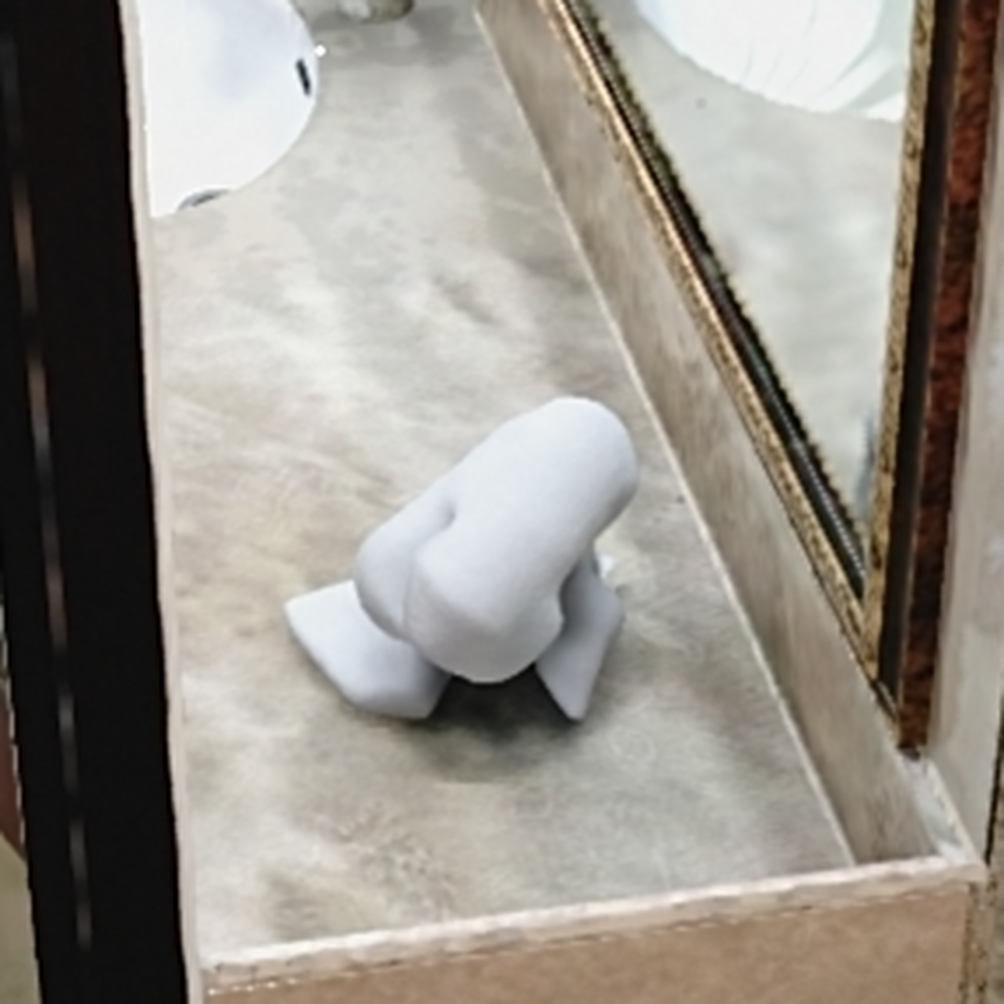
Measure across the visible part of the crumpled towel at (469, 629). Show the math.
Physical size ≈ 20.2 cm
Opposite edges: (371, 712), (636, 492)
Size in pixels = sqrt((636 - 371)^2 + (712 - 492)^2) = 344 px
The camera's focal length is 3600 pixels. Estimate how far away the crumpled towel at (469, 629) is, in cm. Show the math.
Distance = focal length * physical size / size in pixels = 3600 * 20.2 / 344 = 211.4 cm
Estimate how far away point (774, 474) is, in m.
1.99
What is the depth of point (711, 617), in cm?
216.6
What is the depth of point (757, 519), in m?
2.10
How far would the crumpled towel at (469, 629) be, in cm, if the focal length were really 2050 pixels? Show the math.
Distance = focal length * physical size / size in pixels = 2050 * 20.2 / 344 = 120.4 cm
